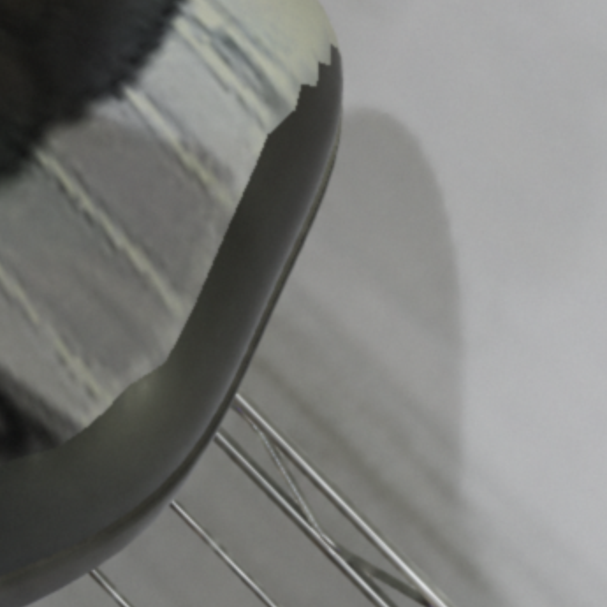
Prompt: i need the depth for point 507,217
I need it in mm. Tell me briefly.
Response: It's about 1152 millimetres away.

Prompt: From the camera, how far is point 365,109 (mm)? Tell me briefly.
Response: It's roughly 1169 millimetres from the lens.

Prompt: So how far away from us is point 303,454 in this picture (mm)? Tell me briefly.
Response: It's roughly 1196 millimetres from the lens.

Prompt: Give the depth of point 379,604 relative to the camera. I need it in mm. Tell me briefly.
Response: Somewhere near 1203 millimetres.

Prompt: Looking at this photo, what's the depth of point 505,294 (mm)? Tell me briefly.
Response: 1170 millimetres from the camera.

